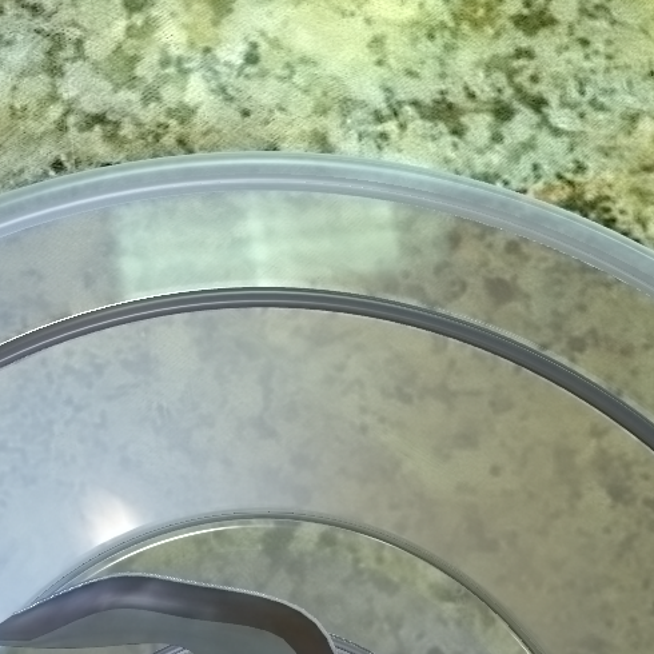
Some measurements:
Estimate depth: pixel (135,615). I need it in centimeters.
About 23.2 cm.
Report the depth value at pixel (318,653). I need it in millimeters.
Its depth is about 233 mm.
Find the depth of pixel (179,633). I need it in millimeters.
Pixel (179,633) sits about 232 mm away.
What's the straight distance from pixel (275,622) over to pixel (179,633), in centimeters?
Just about 2.2 cm.
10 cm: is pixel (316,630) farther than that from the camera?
Yes
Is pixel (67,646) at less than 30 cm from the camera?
Yes
